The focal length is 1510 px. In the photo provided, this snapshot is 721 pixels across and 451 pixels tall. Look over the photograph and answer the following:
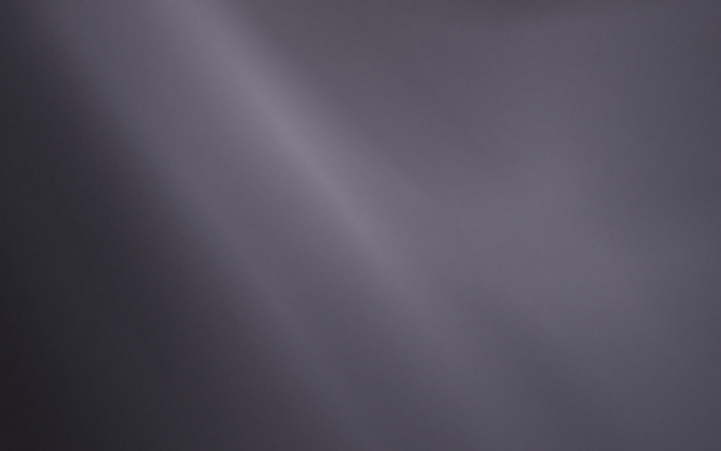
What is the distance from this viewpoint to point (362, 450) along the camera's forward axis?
0.09 meters

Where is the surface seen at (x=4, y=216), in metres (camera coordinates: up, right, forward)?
(0.001, -0.027, 0.115)

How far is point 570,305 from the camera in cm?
9.4

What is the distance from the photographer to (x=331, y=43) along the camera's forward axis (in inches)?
4.68

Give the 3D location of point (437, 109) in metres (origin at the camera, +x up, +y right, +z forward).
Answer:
(0.009, 0.006, 0.112)

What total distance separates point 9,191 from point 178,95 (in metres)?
0.01

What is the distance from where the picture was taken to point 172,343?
3.87 inches

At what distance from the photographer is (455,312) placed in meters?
0.09

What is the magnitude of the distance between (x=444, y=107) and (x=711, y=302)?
0.03 meters

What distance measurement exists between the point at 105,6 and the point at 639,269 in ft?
0.17

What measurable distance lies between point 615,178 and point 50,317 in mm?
41

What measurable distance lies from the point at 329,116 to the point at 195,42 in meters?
0.01

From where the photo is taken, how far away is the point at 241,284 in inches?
3.86

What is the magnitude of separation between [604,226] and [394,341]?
18mm

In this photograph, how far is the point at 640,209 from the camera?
0.338 ft

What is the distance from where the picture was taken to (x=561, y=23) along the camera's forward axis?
12.4 cm

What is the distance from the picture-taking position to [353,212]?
0.10 metres

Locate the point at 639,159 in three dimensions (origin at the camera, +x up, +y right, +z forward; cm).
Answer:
(0.5, 2.0, 10.8)
